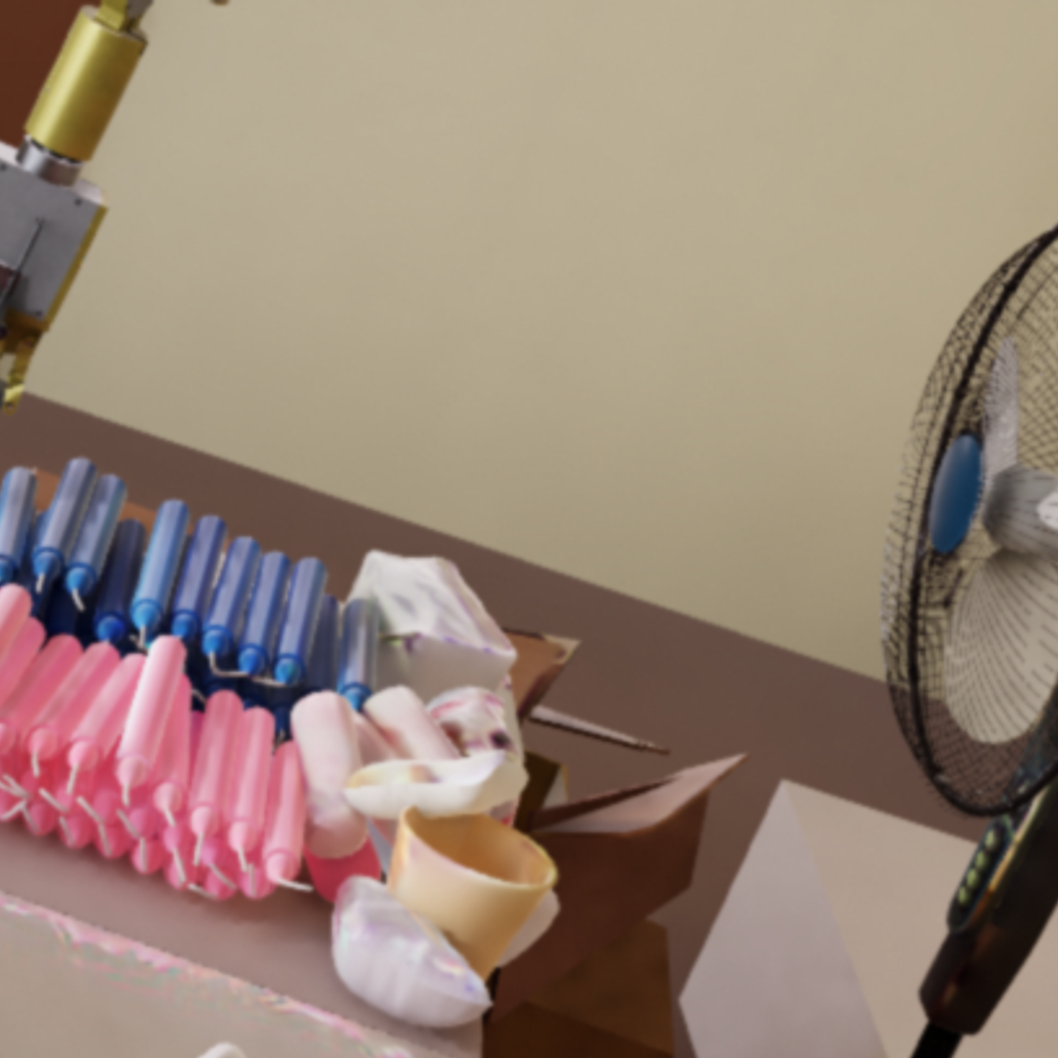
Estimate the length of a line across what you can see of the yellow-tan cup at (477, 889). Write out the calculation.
True size ≈ 9.6 cm
Edge pixels: (396, 830), (524, 923)
Apparent size = sqrt((524 - 396)^2 + (923 - 830)^2) = 158 px
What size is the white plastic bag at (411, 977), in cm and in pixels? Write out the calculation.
True size ≈ 11.2 cm
Edge pixels: (334, 900), (458, 1024)
Apparent size = sqrt((458 - 334)^2 + (1024 - 900)^2) = 175 px
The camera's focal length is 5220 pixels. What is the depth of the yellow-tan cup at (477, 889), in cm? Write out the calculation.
Distance = focal length * true size / apparent size = 5220 * 9.6 / 158 = 317.2 cm
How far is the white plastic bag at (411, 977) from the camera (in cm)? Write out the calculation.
Distance = focal length * true size / apparent size = 5220 * 11.2 / 175 = 334.1 cm
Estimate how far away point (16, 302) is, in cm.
337.5
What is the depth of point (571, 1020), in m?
3.933
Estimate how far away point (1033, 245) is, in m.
3.902
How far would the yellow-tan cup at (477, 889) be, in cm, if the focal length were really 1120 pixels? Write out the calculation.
Distance = focal length * true size / apparent size = 1120 * 9.6 / 158 = 68.1 cm
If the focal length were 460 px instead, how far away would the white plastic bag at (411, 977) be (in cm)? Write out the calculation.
Distance = focal length * true size / apparent size = 460 * 11.2 / 175 = 29.4 cm
